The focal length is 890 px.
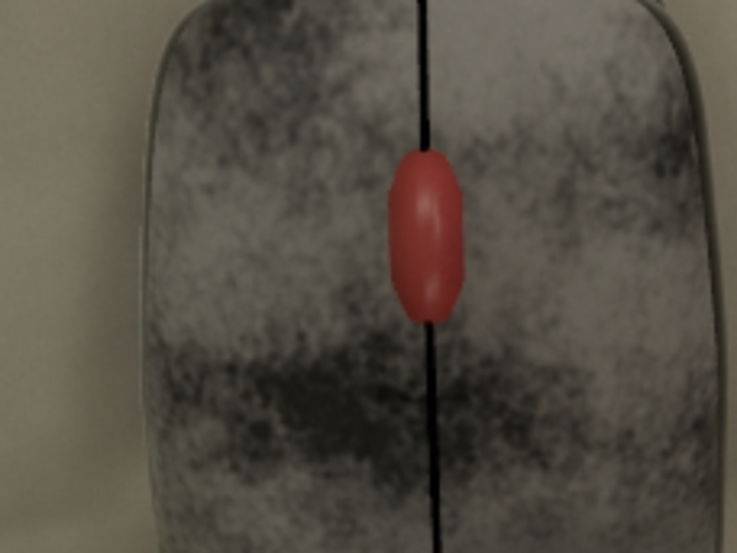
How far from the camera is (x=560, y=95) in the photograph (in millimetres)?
72

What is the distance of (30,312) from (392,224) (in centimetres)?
5.7

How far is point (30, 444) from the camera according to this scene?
0.386ft

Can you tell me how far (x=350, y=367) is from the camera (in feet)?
0.24

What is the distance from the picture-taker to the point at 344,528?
0.08m

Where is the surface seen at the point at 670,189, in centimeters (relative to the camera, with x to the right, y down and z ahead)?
(2.5, -0.7, 7.2)

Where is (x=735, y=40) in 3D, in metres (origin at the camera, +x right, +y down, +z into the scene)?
(0.038, -0.025, 0.091)

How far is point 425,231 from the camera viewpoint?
0.07 m

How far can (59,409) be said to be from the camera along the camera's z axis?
0.12 meters

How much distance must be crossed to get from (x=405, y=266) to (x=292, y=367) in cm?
1.3

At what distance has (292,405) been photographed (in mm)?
75

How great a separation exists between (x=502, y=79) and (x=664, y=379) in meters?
0.03

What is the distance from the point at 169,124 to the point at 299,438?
0.03 meters

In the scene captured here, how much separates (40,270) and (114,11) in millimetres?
30

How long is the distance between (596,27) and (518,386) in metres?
0.03

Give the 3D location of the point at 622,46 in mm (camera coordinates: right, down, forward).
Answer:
(21, -19, 73)

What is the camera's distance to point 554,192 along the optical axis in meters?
0.07

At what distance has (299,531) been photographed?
76 millimetres
